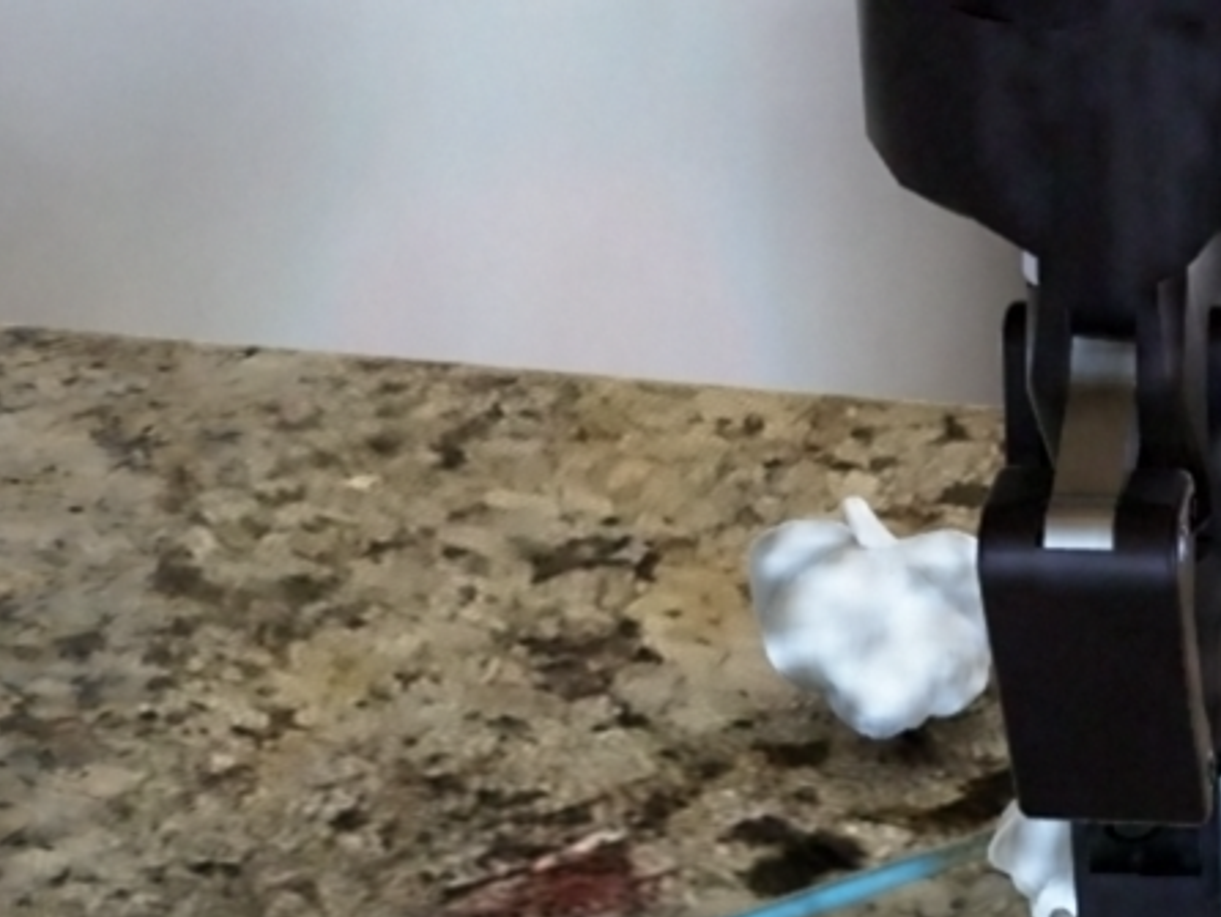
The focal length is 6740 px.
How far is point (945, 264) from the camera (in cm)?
262.2
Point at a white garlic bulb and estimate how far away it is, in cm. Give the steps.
Position in the image: (896, 661)
Opposite edges: (855, 498), (885, 738)
Size in the image = sqrt((885 - 855)**2 + (738 - 498)**2) = 242 px
True size ~ 4.5 cm
Distance = focal length * true size / size in the image = 6740 * 4.5 / 242 = 125.3 cm
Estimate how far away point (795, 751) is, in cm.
124.7
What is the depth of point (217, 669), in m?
1.284
